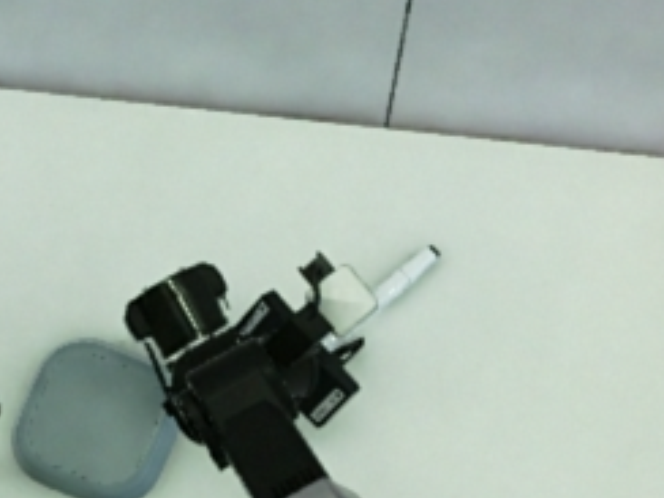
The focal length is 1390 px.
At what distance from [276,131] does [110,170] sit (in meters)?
0.149

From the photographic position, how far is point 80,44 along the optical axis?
1149mm

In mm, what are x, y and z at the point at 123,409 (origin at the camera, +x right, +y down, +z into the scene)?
(-170, 131, 1125)

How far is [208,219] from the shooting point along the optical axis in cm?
120.1

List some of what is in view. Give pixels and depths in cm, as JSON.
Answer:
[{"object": "grey blue tray", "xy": [80, 425], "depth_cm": 111.9}]

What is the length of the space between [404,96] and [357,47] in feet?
0.310

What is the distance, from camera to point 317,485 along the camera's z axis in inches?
33.79

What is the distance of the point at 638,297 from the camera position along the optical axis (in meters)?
1.193

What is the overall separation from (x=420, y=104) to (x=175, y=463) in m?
0.368

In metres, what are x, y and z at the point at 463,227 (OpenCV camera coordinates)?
(0.113, -0.018, 1.207)

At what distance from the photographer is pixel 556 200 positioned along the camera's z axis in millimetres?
1216

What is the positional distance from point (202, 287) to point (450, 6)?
27.1 cm

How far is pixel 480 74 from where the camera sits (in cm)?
112.8

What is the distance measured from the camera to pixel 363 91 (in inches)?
46.55

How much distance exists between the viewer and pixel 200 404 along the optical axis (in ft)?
2.988
